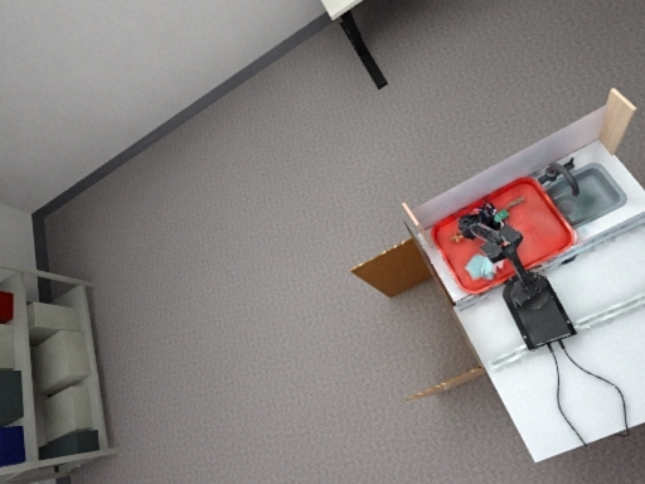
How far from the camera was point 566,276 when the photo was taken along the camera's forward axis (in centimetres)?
144.8

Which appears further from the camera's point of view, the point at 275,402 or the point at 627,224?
the point at 275,402

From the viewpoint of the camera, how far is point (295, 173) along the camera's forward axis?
2877 mm

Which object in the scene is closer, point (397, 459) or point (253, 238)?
point (397, 459)

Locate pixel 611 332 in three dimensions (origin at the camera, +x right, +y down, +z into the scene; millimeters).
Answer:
(902, 281, 1357)

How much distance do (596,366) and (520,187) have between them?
2.079 ft

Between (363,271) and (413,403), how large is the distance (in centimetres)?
82.0

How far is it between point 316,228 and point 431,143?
2.797ft

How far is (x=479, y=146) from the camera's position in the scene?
8.009 feet

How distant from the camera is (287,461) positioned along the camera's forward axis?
2362mm

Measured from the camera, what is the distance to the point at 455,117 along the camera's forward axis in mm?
2546

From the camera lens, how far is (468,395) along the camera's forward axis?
2114 millimetres

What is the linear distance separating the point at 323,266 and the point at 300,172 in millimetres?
676

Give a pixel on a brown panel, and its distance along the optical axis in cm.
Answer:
(398, 279), 214.4 cm

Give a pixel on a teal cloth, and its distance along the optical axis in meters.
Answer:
[476,271], 1.523 meters

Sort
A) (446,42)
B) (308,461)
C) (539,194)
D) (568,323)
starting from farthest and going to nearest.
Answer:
(446,42)
(308,461)
(539,194)
(568,323)

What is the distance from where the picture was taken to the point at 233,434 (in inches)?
99.58

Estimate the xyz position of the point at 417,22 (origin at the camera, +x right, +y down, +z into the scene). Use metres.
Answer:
(0.621, -1.434, 2.838)

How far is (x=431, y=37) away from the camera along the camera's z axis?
2.77 meters
